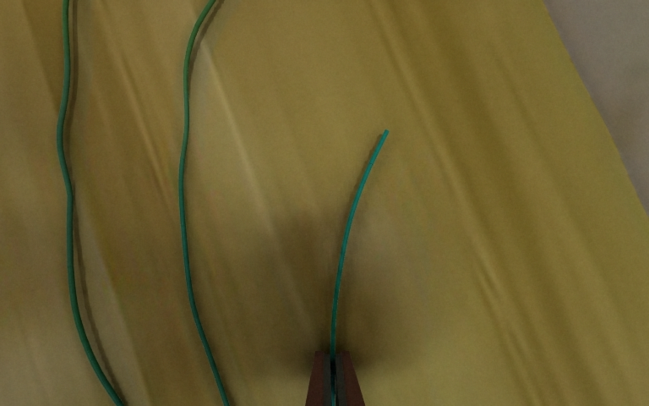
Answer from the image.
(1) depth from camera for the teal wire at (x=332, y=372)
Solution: about 11.0 cm
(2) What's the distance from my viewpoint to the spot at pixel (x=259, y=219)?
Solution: about 12.3 cm
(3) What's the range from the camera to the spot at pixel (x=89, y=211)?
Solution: about 12.5 cm
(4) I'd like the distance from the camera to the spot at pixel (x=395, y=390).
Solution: about 11.7 cm
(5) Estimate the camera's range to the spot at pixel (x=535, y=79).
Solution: about 12.6 cm
